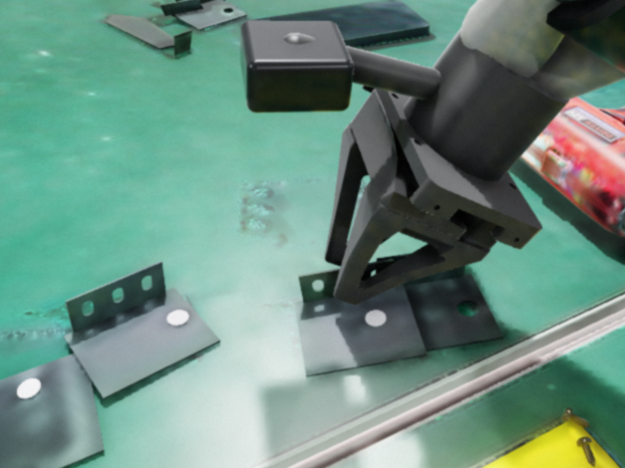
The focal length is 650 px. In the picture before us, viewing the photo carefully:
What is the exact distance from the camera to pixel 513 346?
0.337 m

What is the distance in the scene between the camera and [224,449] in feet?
0.977

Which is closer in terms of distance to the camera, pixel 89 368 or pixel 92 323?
pixel 89 368

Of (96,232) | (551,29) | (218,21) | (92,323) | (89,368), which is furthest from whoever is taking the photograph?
(218,21)

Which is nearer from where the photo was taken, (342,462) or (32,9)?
(342,462)

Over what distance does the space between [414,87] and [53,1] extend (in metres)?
0.559

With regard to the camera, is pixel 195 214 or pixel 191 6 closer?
pixel 195 214

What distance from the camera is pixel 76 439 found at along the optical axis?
30.1 cm

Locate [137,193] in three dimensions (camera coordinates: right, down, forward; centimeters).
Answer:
(-11.8, -2.7, 44.0)

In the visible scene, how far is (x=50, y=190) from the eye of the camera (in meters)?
0.445

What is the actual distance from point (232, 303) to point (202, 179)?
0.390 ft

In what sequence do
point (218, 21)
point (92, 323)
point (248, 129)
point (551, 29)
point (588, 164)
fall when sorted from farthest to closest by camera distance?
point (218, 21)
point (248, 129)
point (588, 164)
point (92, 323)
point (551, 29)

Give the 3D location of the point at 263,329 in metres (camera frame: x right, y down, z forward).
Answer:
(-0.026, 0.051, 0.350)

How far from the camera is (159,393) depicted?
12.63 inches

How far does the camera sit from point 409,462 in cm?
29.5

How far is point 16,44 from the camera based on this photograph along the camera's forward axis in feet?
2.023

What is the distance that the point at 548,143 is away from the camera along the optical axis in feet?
1.348

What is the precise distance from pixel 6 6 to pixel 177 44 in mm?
237

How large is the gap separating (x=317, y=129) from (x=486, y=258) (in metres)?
0.174

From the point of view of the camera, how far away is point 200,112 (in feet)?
1.695

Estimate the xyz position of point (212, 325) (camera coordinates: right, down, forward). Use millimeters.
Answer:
(-54, 49, 352)

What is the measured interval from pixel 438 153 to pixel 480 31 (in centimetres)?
5.3

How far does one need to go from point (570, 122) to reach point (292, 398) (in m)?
0.244
